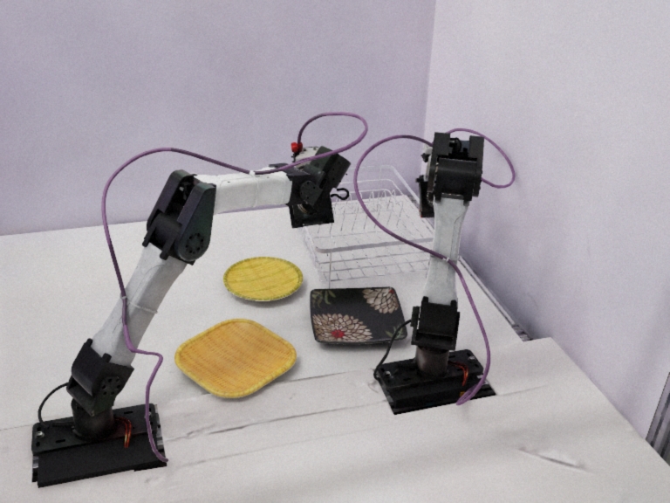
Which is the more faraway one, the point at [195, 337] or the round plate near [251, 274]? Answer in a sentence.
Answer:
My answer is the round plate near [251, 274].
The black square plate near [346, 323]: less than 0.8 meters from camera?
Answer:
no
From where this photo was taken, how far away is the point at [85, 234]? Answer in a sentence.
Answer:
The camera is 1.82 meters from the point at [85, 234].
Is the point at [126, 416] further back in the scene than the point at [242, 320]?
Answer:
no
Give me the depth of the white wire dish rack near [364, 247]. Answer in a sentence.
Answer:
The white wire dish rack near [364, 247] sits about 1.60 meters away.
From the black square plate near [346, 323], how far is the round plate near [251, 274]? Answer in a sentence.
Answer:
That's roughly 0.28 meters.
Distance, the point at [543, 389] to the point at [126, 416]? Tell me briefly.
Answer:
About 0.77 meters apart.
